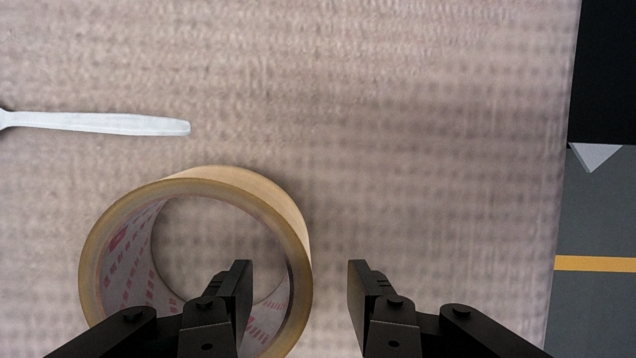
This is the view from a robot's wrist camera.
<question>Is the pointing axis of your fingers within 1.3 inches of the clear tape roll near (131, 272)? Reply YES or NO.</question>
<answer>NO.</answer>
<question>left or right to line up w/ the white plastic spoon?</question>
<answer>Left.</answer>
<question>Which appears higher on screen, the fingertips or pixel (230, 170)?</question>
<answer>Pixel (230, 170).</answer>
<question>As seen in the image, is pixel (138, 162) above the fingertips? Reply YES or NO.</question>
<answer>YES.</answer>
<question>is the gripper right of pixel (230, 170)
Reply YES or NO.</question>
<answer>YES.</answer>
